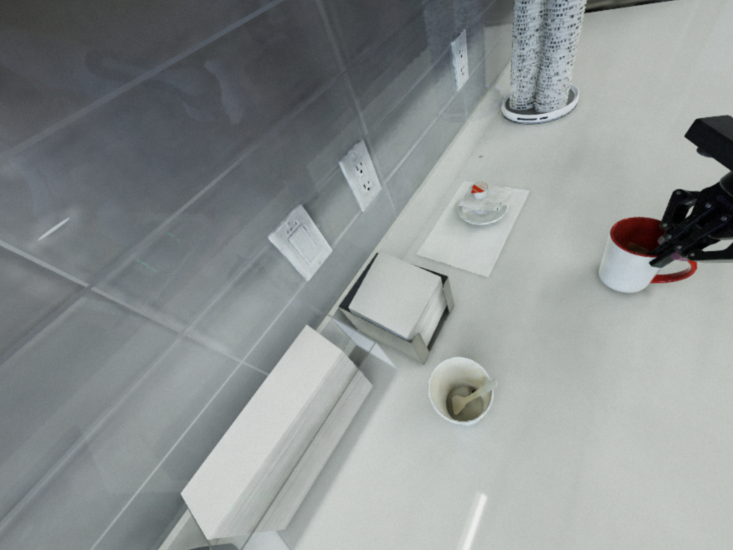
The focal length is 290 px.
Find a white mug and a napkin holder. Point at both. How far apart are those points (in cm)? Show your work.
White mug: pixel (644, 231), depth ≈ 49.0 cm
Napkin holder: pixel (419, 351), depth ≈ 49.8 cm
Offset in the image plane ≈ 43.9 cm
Depth offset = 49.8 − 49.0 = 0.8 cm
Distance = √(offset in the image plane² + depth offset²) = √(43.9² + 0.8²) = 43.9 cm
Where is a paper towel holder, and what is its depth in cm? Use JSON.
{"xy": [309, 480], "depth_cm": 40.4}
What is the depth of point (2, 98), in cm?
19.7
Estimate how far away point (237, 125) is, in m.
0.326
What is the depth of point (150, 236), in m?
0.287
